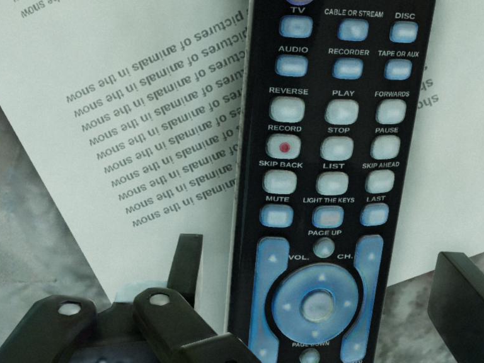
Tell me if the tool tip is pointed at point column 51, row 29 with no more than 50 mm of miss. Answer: Nope.
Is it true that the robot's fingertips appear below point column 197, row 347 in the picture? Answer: Nope.
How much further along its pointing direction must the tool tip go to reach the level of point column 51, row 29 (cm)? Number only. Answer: 1.2
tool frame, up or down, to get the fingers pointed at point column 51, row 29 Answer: up
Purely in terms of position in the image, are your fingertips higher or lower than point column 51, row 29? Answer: Lower.
